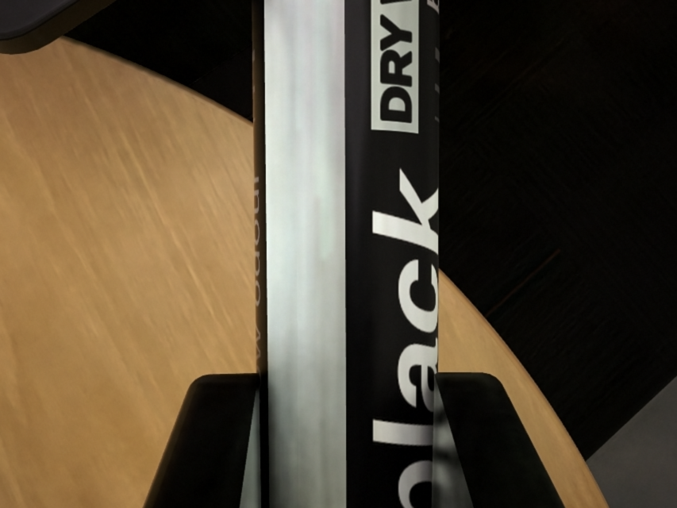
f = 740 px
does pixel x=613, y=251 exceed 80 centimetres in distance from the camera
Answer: Yep.
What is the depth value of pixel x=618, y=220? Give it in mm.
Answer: 1011 millimetres from the camera.
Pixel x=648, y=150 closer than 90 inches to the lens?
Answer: Yep.
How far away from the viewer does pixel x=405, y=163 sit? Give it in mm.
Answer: About 62 millimetres.
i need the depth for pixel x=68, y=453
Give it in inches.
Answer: Around 11.5 inches.
